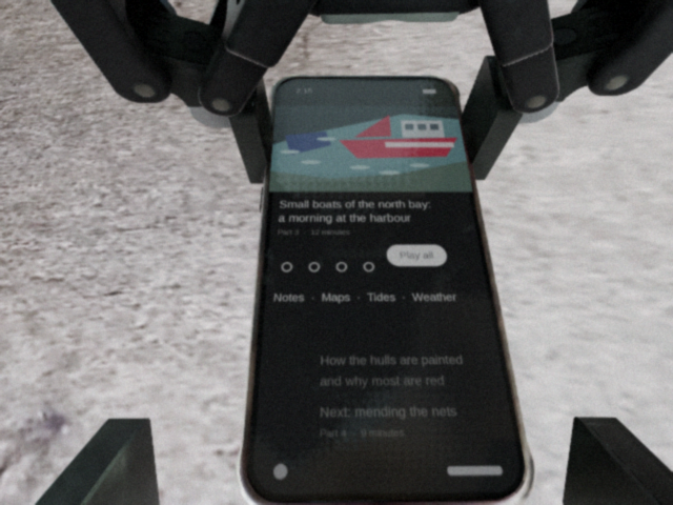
(1) Depth estimate for the black smartphone seen at x=373, y=288, please.
A. 0.080 metres
B. 0.199 metres
C. 0.051 metres
D. 0.126 metres
Solution: D
(2) Is it the surface at x=517, y=196 or the surface at x=277, y=298 that's farther from the camera?
A. the surface at x=277, y=298
B. the surface at x=517, y=196
Solution: B
(3) what depth is the surface at x=162, y=104 at
A. 0.156 metres
B. 0.288 metres
Solution: B
(4) Estimate the camera's range to the surface at x=591, y=466.
A. 0.010 metres
B. 0.040 metres
C. 0.080 metres
D. 0.020 metres
Solution: C
(5) what is distance of the surface at x=40, y=123 to the camera
A. 0.594 metres
B. 0.280 metres
Solution: B
(6) Next, the distance between the black smartphone seen at x=373, y=288 and the surface at x=40, y=123.
A. 0.094 metres
B. 0.160 metres
C. 0.271 metres
D. 0.460 metres
Solution: C
